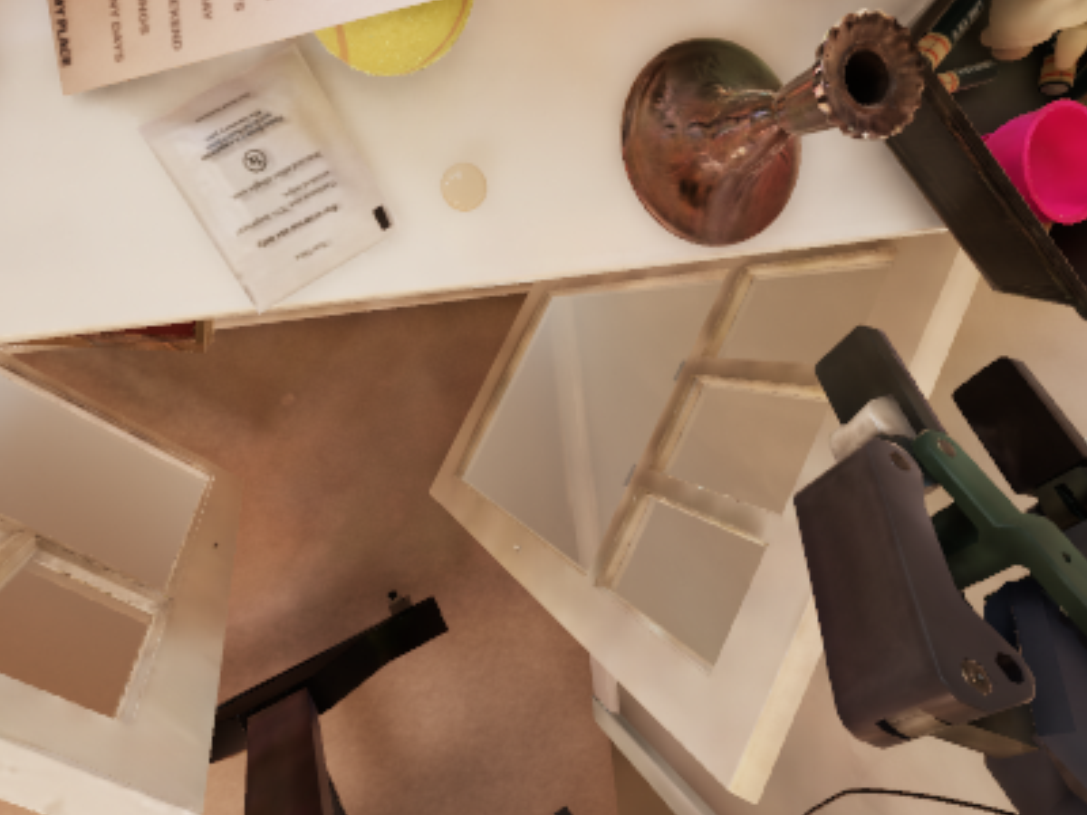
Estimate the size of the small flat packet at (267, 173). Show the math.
Real size: about 8.1 cm
Edges: (214, 84), (327, 274)
Size in pixels = sqrt((327 - 214)^2 + (274 - 84)^2) = 221 px
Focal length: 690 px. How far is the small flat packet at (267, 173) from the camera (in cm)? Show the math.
Depth = focal length * real size / size in pixels = 690 * 8.1 / 221 = 25.3 cm
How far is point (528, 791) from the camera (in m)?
1.47
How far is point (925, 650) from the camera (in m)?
0.12
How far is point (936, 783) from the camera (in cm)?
70.7
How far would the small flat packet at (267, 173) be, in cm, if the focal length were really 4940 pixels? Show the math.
Depth = focal length * real size / size in pixels = 4940 * 8.1 / 221 = 181.1 cm
